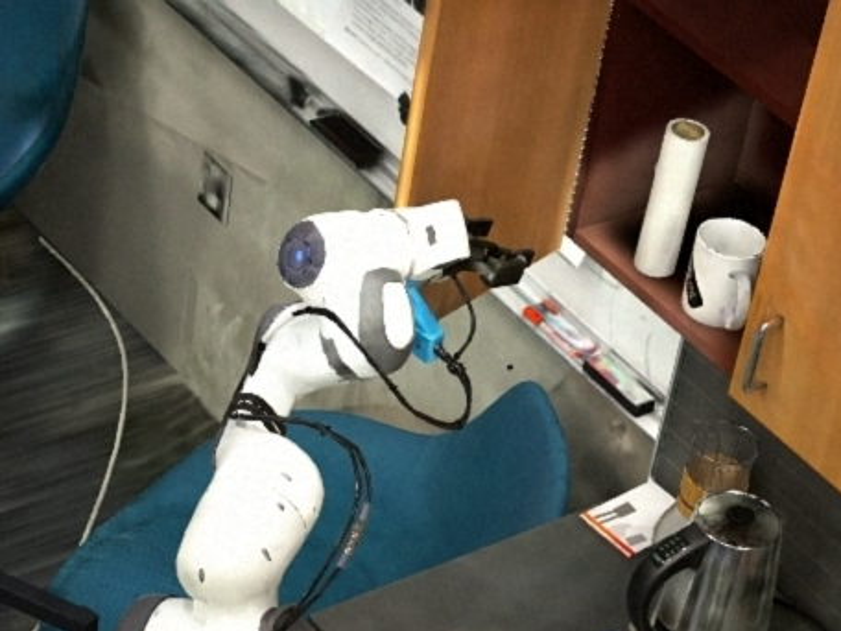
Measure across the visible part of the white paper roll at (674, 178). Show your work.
Actual size ≈ 20.9 cm
Endpoints: (649, 276), (690, 120)
Size in pixels = √((690 − 649)² + (276 − 120)²) = 161 px
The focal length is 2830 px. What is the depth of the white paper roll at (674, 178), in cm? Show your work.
Depth = focal length × actual size ÷ size in pixels = 2830 × 20.9 ÷ 161 = 367.4 cm
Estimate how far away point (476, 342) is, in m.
4.622
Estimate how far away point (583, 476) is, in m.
4.497
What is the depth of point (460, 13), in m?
3.089
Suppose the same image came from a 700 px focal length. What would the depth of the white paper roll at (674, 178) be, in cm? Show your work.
Depth = focal length × actual size ÷ size in pixels = 700 × 20.9 ÷ 161 = 90.9 cm
